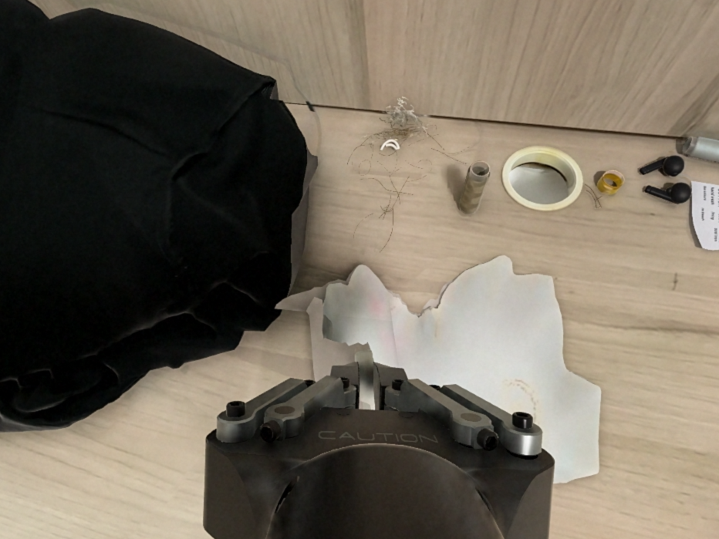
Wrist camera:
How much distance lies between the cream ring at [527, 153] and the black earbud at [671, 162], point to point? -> I get 12.1 centimetres.
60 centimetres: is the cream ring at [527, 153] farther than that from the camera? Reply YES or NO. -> NO
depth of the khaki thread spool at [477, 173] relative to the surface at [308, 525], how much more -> It's 29.9 centimetres farther away.
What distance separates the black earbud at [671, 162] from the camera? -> Around 39.1 centimetres.
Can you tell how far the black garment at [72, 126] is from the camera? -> It's 30.1 centimetres away.
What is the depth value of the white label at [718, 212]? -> That's 38.4 centimetres.
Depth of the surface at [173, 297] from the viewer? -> The depth is 30.7 centimetres.
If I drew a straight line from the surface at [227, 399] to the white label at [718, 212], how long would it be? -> About 45.6 centimetres, straight-line.
